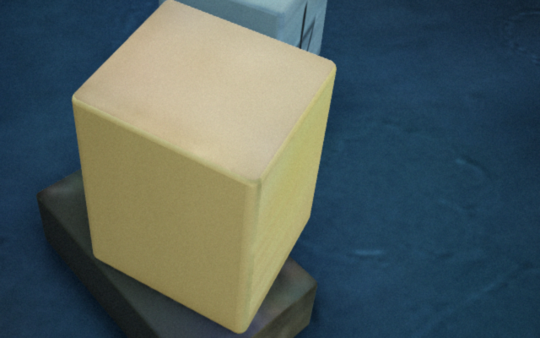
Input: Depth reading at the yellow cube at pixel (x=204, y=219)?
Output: Approximately 9.5 in.
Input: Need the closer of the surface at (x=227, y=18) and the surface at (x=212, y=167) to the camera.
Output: The surface at (x=212, y=167).
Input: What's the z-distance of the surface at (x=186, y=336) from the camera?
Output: Approximately 10.8 in.
